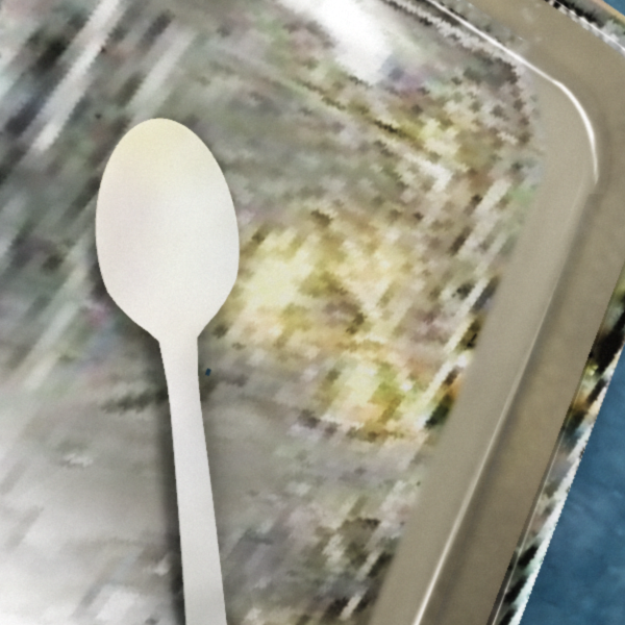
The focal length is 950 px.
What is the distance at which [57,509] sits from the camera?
222mm

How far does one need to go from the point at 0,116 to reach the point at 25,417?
0.229ft

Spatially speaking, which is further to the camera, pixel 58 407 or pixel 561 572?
pixel 561 572

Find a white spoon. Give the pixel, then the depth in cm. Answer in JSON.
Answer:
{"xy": [153, 232], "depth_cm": 22.2}

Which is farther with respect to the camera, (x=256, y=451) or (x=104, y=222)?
(x=256, y=451)

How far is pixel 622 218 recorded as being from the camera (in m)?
0.25

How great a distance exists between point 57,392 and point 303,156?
83 millimetres

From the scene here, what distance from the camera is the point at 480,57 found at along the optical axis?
25.0cm

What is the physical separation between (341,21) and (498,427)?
0.374 ft

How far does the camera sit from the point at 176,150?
0.22 metres

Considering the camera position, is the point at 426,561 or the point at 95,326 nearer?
the point at 95,326

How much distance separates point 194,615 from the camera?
8.97 inches

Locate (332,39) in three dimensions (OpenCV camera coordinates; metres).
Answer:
(0.005, -0.068, 0.236)

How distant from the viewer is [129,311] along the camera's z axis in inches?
8.60

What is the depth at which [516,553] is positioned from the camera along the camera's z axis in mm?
243

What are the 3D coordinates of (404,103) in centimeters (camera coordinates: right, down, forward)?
(2.4, -5.4, 24.4)

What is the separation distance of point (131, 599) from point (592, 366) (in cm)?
13.0

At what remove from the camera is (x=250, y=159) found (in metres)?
0.23
